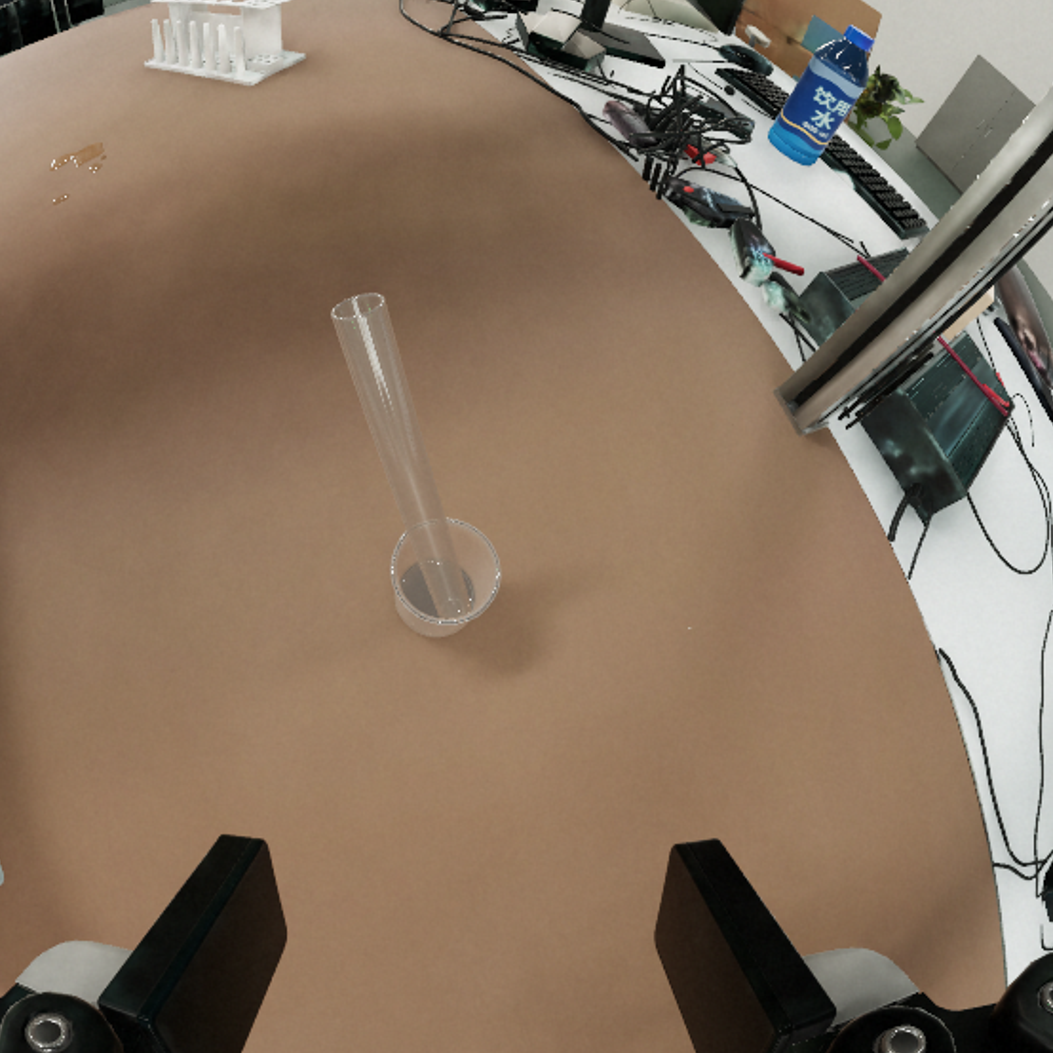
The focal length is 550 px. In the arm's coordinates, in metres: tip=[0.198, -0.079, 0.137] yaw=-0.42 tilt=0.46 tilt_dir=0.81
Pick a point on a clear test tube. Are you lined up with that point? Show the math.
Clear test tube: pixel (421, 497)
Going straight down, the gripper lands at: (410, 769)
Gap right in the picture ≈ -0.003 m
Gap up in the picture ≈ 0.112 m
Picture right, in the arm's axes = (cos(yaw), sin(yaw)) = (cos(-0.42), sin(-0.42)) = (0.913, -0.408)
Picture up, in the arm's axes = (-sin(yaw), cos(yaw)) = (0.408, 0.913)
Move = gap right * picture right + gap up * picture up = -0.003 * (0.913, -0.408) + 0.112 * (0.408, 0.913) = (0.043, 0.103) m
Goal = tip + move = (0.198, -0.079) + (0.043, 0.103) = (0.241, 0.024) m
Distance to move = sqrt(0.043^2 + 0.103^2) = 0.112 m
Lined up (within 0.02 m)? 0.112 >= 0.02, so no
